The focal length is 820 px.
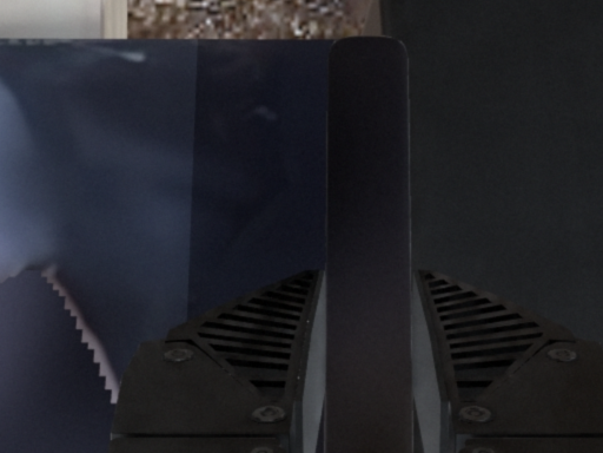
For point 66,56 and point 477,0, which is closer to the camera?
point 66,56

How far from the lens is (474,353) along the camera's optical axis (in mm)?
136

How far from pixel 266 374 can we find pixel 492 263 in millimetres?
515

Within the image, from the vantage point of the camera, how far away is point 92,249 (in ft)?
0.65

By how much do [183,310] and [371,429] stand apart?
51mm

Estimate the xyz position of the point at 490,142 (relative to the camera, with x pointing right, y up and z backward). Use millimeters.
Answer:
(150, 67, -639)

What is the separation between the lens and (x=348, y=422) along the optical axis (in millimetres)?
182

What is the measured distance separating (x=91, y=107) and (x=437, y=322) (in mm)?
104

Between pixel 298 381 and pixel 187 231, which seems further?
pixel 187 231

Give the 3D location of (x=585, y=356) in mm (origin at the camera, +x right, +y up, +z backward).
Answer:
(47, -22, -133)

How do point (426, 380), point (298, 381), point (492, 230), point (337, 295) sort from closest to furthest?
point (298, 381) → point (426, 380) → point (337, 295) → point (492, 230)

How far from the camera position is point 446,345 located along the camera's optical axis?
139 millimetres

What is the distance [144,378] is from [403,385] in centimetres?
7.2

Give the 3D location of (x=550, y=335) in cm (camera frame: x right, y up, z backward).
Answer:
(4.4, -1.9, -14.1)

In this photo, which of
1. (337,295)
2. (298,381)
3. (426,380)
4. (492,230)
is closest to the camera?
(298,381)

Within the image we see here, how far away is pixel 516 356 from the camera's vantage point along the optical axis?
0.13 metres

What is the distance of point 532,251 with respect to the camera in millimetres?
626

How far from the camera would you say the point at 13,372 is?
0.634ft

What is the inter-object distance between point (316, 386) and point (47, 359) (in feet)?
0.23

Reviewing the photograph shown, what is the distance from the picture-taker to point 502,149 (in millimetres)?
638

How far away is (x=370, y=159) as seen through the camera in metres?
0.19

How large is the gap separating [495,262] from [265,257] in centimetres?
45.8
